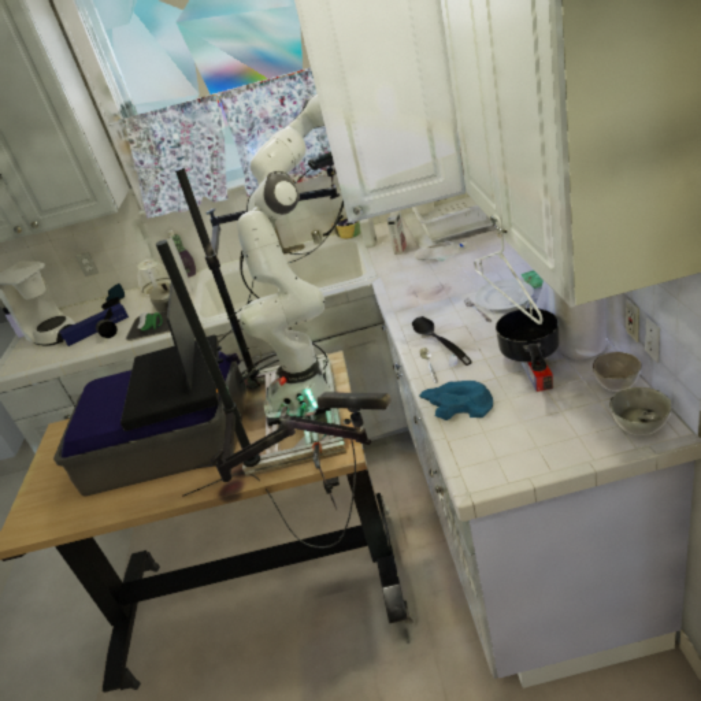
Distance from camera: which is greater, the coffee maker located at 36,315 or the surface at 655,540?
coffee maker located at 36,315
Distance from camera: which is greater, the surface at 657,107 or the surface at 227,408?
surface at 227,408
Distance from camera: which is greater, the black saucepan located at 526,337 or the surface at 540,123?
black saucepan located at 526,337
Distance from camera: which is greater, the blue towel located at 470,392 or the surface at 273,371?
surface at 273,371
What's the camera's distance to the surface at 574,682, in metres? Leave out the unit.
2.07
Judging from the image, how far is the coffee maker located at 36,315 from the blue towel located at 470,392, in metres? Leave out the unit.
2.12
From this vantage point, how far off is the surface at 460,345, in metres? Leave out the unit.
2.17
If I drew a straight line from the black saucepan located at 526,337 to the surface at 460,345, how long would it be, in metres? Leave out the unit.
0.23
